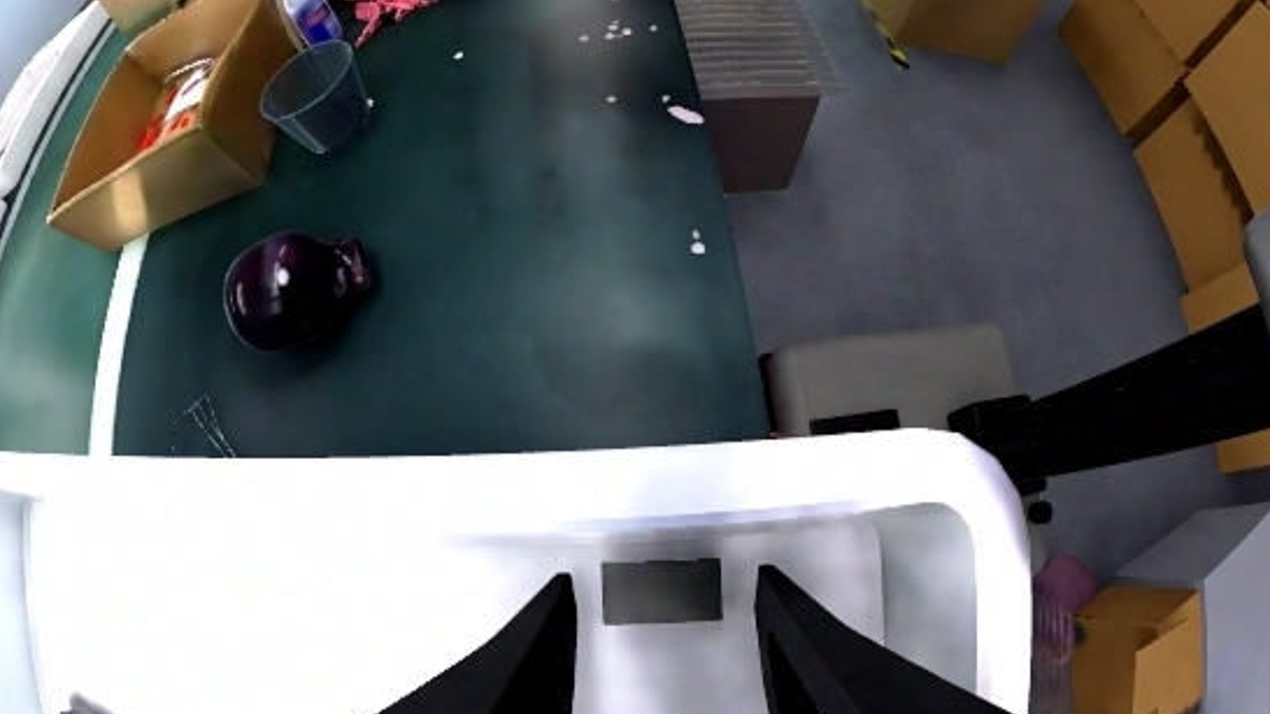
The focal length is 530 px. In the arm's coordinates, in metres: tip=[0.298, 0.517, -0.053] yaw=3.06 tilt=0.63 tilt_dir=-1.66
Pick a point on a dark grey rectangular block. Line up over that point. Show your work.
Dark grey rectangular block: at (652, 591)
Going straight down, the gripper lands at: (665, 586)
Error right in the picture ≈ -0.003 m
Error up in the picture ≈ -0.001 m
Picture right, in the arm's axes = (cos(yaw), sin(yaw)) = (cos(3.06), sin(3.06)) = (-0.997, 0.082)
Picture up, in the arm's axes = (-sin(yaw), cos(yaw)) = (-0.082, -0.997)
Move = error right × picture right + error up × picture up = -0.003 × (-0.997, 0.082) + (-0.001) × (-0.082, -0.997) = (0.003, 0.001) m
New position = tip + move = (0.298, 0.517) + (0.003, 0.001) = (0.301, 0.518) m
Length of the move = √(0.003² + 0.001²) = 0.003 m
Lined up before moving (within 0.02 m)? 0.003 < 0.02, so yes
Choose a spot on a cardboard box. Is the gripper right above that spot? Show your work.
Cardboard box: at (129, 177)
Going straight down, the gripper lands at: (665, 586)
Error right in the picture ≈ -0.325 m
Error up in the picture ≈ 0.205 m
Picture right, in the arm's axes = (cos(yaw), sin(yaw)) = (cos(3.06), sin(3.06)) = (-0.997, 0.082)
Picture up, in the arm's axes = (-sin(yaw), cos(yaw)) = (-0.082, -0.997)
Move = error right × picture right + error up × picture up = -0.325 × (-0.997, 0.082) + 0.205 × (-0.082, -0.997) = (0.307, -0.231) m
New position = tip + move = (0.298, 0.517) + (0.307, -0.231) = (0.605, 0.286) m
Length of the move = √(0.307² + (-0.231)²) = 0.384 m
Lined up (within 0.02 m)? 0.384 ≥ 0.02, so no
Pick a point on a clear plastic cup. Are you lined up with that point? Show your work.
Clear plastic cup: at (319, 105)
Going straight down, the gripper lands at: (665, 586)
Error right in the picture ≈ -0.177 m
Error up in the picture ≈ 0.227 m
Picture right, in the arm's axes = (cos(yaw), sin(yaw)) = (cos(3.06), sin(3.06)) = (-0.997, 0.082)
Picture up, in the arm's axes = (-sin(yaw), cos(yaw)) = (-0.082, -0.997)
Move = error right × picture right + error up × picture up = -0.177 × (-0.997, 0.082) + 0.227 × (-0.082, -0.997) = (0.158, -0.241) m
New position = tip + move = (0.298, 0.517) + (0.158, -0.241) = (0.456, 0.276) m
Length of the move = √(0.158² + (-0.241)²) = 0.288 m
Lined up (within 0.02 m)? 0.288 ≥ 0.02, so no
